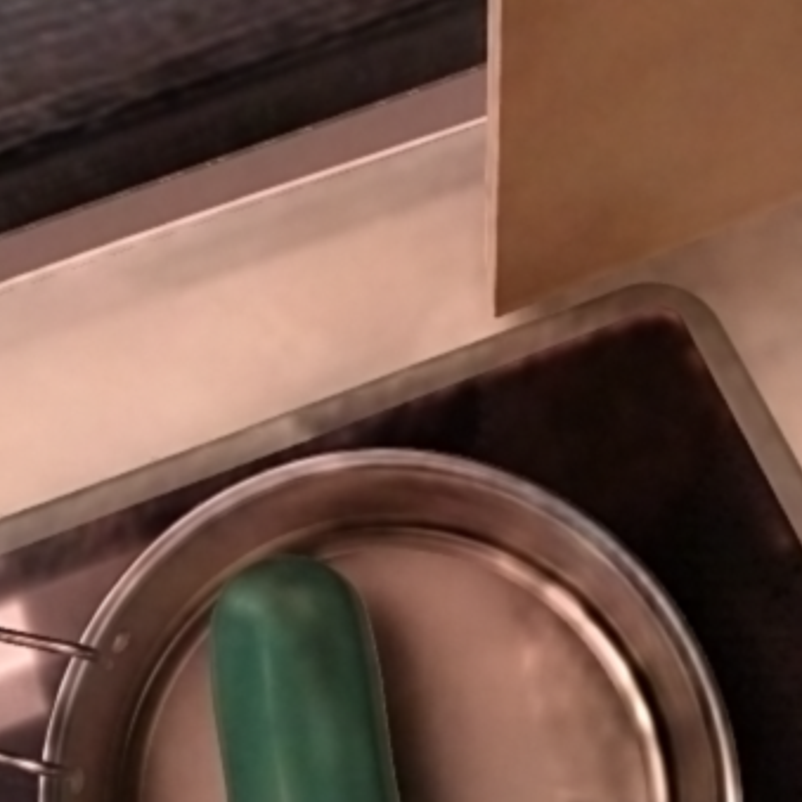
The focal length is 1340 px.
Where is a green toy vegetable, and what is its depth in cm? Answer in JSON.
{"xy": [318, 800], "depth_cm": 19.2}
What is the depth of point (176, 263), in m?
0.269
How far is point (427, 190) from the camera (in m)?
0.272
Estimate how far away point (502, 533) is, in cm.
22.8
